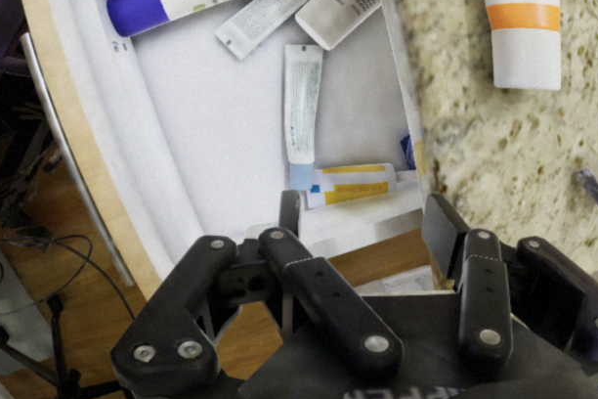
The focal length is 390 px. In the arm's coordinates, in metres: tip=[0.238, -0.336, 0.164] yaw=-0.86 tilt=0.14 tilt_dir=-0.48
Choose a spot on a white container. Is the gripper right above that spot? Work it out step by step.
White container: at (318, 22)
Where the gripper would land: (313, 141)
Gap right in the image ≈ -0.004 m
Gap up in the image ≈ 0.088 m
Image right, in the arm's axes = (cos(yaw), sin(yaw)) = (cos(-0.86), sin(-0.86)) = (0.652, -0.758)
Image up, in the arm's axes = (-sin(yaw), cos(yaw)) = (0.758, 0.652)
Move = gap right · image right + gap up · image up = -0.004 · (0.652, -0.758) + 0.088 · (0.758, 0.652) = (0.064, 0.060) m
Goal = tip + move = (0.238, -0.336) + (0.064, 0.060) = (0.302, -0.276) m
Length of the move = √(0.064² + 0.060²) = 0.088 m
Lined up (within 0.02 m)? 0.088 ≥ 0.02, so no
